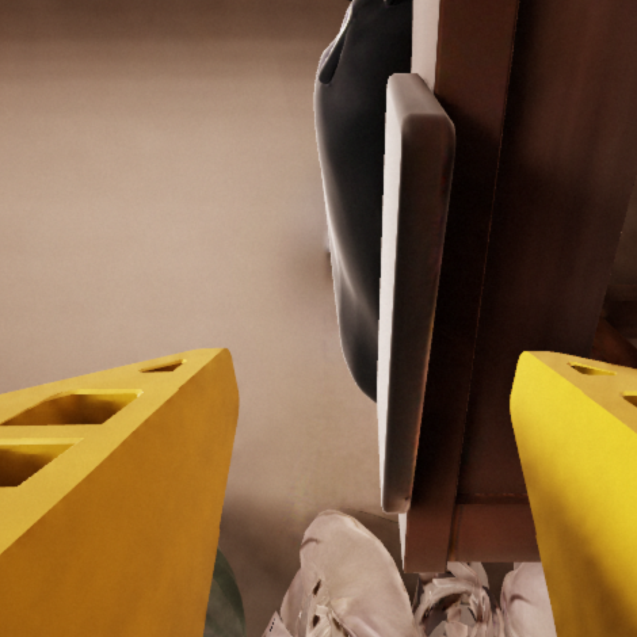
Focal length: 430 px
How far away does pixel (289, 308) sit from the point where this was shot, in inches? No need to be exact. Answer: Close to 20 inches.
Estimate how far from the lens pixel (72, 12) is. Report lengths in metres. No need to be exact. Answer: It's 0.41 metres away.
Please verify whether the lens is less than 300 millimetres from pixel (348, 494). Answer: No.
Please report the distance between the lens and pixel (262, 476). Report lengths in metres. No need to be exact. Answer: 0.60 metres from the camera.
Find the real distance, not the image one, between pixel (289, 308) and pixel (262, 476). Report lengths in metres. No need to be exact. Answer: That's roughly 0.25 metres.
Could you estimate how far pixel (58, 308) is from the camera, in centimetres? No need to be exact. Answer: 53 centimetres from the camera.
